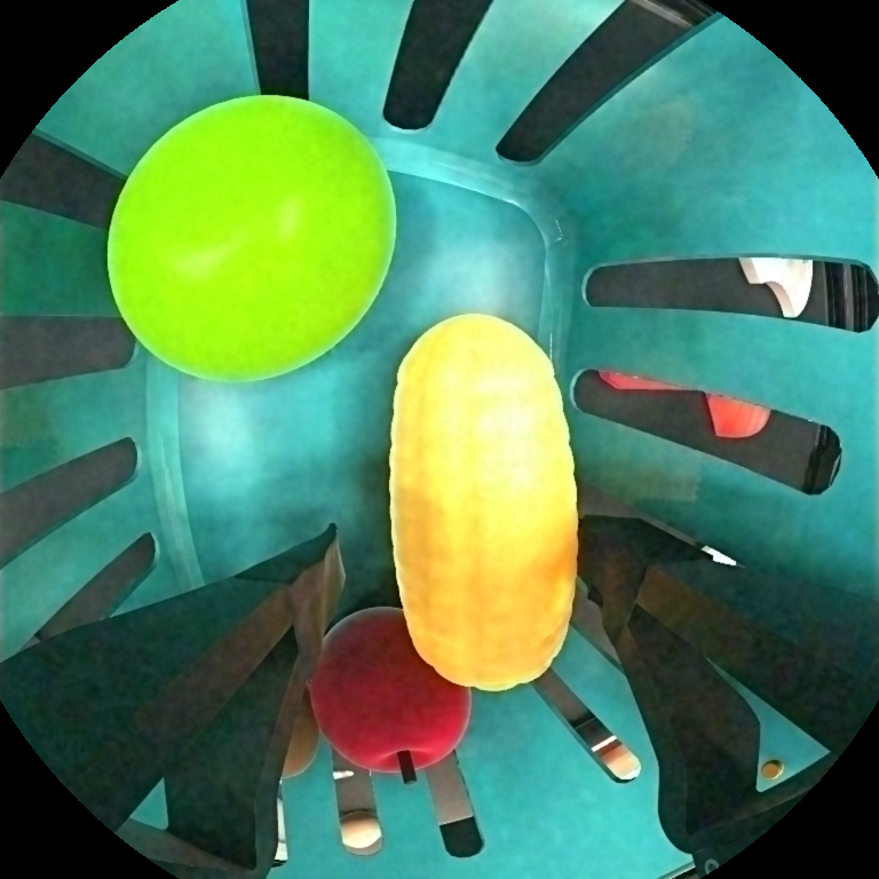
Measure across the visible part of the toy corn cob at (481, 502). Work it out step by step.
True span ≈ 3.6 cm
Edge pixels: (390, 506), (576, 498)
Span in pixels = √((576 - 390)² + (506 - 498)²) = 186 px
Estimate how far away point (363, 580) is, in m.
0.11
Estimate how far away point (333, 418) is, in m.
0.09
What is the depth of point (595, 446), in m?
0.09
